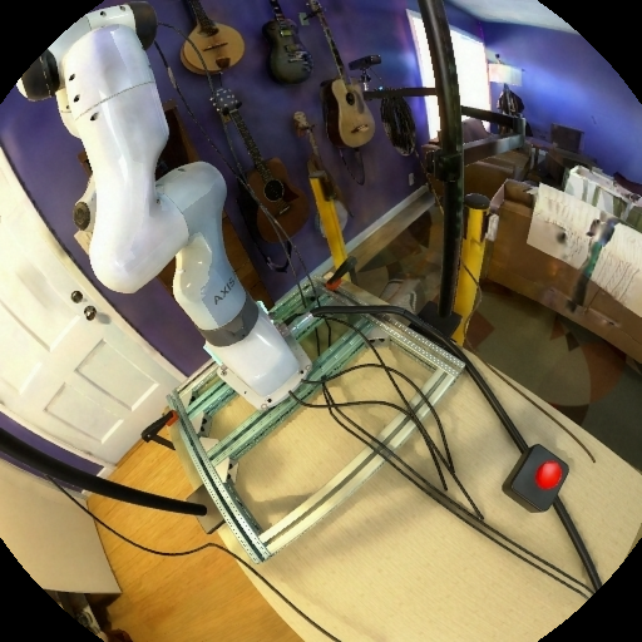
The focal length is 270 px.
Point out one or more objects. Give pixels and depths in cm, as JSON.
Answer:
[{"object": "barrier post", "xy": [487, 230], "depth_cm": 53.2}, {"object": "electric guitar", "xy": [285, 47], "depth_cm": 85.4}]

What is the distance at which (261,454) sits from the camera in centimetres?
45.6

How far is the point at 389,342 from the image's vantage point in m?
0.531

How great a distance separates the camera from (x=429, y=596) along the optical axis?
8.76 inches

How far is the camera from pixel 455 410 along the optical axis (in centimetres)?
41.5

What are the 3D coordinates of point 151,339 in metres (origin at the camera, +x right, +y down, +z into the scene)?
(-0.978, 0.105, 1.319)

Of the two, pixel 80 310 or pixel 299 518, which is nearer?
pixel 299 518

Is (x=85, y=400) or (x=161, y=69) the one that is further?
(x=85, y=400)

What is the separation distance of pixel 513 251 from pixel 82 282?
2190 millimetres

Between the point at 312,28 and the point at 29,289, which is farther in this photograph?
the point at 312,28

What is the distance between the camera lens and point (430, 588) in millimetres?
231

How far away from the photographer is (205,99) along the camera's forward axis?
908mm

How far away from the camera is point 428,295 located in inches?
65.58

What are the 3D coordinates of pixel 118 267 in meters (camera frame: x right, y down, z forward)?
(-0.237, -0.062, 0.245)

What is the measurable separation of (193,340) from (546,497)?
5.691 feet

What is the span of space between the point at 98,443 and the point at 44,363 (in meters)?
0.718

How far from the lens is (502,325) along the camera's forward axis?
1.370 meters

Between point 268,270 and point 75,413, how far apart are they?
1606 mm
